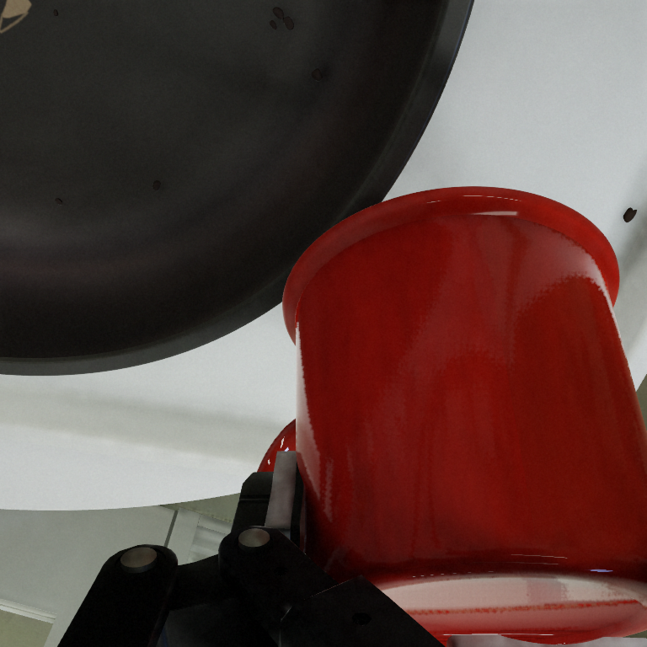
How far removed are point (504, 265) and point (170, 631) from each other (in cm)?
9.3

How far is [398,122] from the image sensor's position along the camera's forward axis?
0.575 feet

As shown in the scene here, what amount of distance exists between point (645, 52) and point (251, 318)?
0.159m

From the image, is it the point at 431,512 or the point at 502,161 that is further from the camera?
the point at 502,161

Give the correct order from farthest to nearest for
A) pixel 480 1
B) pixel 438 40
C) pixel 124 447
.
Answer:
pixel 124 447 > pixel 480 1 > pixel 438 40

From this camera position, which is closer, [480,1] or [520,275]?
[520,275]

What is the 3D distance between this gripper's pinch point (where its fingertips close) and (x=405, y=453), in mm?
56

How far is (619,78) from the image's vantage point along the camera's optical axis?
0.713ft

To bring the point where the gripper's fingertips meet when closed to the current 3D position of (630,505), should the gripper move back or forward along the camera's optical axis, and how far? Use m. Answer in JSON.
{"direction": "back", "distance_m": 0.054}

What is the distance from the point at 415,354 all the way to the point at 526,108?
141 mm

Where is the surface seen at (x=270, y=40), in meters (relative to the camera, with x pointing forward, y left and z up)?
(0.213, 0.018, 0.095)

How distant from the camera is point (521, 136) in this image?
232 mm

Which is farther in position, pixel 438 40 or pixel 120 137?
pixel 120 137

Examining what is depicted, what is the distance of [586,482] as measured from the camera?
0.109 metres

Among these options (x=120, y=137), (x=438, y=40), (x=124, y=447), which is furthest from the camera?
(x=124, y=447)

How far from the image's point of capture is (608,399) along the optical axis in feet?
0.402

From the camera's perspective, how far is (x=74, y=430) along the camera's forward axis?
0.312 meters

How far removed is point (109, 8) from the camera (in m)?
0.211

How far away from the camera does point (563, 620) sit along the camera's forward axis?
0.133 metres

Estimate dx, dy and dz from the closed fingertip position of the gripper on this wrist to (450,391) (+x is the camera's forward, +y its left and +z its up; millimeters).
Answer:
(-47, 10, 26)

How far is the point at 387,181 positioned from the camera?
18.4 cm

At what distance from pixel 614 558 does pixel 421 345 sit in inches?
1.93

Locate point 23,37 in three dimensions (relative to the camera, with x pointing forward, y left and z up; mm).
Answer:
(218, 103, 98)

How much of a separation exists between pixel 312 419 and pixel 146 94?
15.0cm

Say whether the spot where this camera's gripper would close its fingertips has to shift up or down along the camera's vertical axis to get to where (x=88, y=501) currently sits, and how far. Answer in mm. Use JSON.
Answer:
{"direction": "down", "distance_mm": 71}

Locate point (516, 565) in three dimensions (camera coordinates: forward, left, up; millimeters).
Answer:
(100, -31, -38)

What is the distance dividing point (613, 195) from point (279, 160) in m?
0.128
